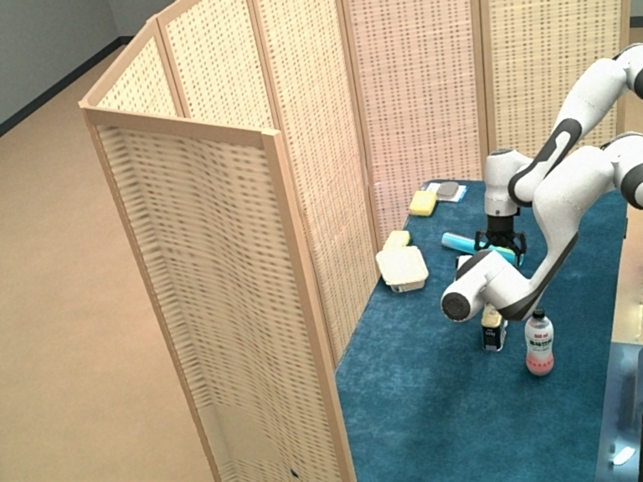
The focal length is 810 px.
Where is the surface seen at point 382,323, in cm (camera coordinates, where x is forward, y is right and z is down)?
(242.4, 18.1, 24.6)

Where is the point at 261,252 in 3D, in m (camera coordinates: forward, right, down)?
(1.573, -0.116, 0.022)

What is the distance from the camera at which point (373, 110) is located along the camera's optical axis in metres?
3.149

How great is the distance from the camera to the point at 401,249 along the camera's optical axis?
8.643 ft

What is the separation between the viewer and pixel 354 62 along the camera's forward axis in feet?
9.949

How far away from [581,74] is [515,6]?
14.77 inches

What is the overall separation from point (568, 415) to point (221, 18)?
4.683 feet

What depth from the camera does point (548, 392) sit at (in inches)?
82.32

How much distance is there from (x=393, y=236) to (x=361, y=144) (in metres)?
0.603

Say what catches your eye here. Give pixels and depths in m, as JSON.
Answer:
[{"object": "blue cylindrical package", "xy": [465, 242], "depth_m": 2.622}, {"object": "yellow sponge", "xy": [424, 207], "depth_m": 2.850}, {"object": "off-white food container", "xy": [395, 271], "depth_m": 2.542}]

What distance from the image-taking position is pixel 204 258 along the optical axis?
5.759 feet

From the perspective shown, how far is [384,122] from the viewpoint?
3.179 metres

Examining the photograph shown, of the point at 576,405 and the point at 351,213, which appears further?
the point at 351,213

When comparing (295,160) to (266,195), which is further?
(295,160)

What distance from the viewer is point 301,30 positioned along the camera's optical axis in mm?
2705

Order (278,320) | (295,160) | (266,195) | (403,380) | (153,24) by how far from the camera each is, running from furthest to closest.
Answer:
(295,160) > (403,380) > (153,24) > (278,320) > (266,195)

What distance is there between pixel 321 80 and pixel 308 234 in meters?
0.551

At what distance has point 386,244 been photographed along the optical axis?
2.707m
